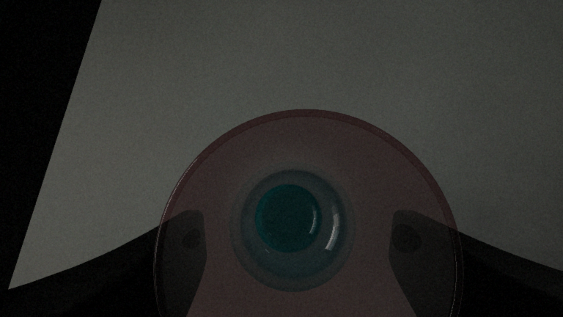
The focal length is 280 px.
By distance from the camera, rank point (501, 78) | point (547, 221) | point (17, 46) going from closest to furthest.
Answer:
point (547, 221) → point (501, 78) → point (17, 46)

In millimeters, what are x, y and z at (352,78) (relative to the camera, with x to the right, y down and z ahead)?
(71, -79, 275)

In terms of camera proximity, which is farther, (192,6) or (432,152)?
(192,6)

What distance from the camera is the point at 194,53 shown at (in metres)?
0.280

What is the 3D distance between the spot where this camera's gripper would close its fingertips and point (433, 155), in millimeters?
214

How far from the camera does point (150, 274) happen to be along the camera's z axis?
62 mm

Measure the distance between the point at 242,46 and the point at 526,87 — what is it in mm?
287

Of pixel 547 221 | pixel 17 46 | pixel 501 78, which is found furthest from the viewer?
pixel 17 46

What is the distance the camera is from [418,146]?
26.3 centimetres

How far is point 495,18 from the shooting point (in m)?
0.286

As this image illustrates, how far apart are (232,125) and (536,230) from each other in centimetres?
29.6

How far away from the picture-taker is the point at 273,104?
0.887 feet

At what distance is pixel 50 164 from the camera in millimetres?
261

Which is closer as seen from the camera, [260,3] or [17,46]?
[260,3]

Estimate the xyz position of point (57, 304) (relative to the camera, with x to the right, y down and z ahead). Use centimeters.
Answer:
(-3.3, 2.2, 4.1)

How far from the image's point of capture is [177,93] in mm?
273

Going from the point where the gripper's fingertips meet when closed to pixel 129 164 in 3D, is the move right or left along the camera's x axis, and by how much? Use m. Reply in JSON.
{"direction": "left", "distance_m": 0.150}

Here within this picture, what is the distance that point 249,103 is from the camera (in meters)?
0.271

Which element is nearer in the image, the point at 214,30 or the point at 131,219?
the point at 131,219

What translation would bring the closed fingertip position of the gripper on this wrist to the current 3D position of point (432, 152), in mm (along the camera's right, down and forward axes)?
(137, -33, 161)

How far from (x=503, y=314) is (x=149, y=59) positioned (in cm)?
31.5

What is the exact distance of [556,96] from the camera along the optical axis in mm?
271

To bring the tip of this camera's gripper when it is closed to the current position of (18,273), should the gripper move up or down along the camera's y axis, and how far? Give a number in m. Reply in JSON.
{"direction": "down", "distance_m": 0.075}

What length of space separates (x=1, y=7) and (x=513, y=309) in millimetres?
1706

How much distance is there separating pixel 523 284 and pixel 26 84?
1.494 metres

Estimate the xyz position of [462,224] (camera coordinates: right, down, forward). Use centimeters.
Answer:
(16.5, 6.0, 25.0)

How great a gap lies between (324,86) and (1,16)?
154.0 centimetres
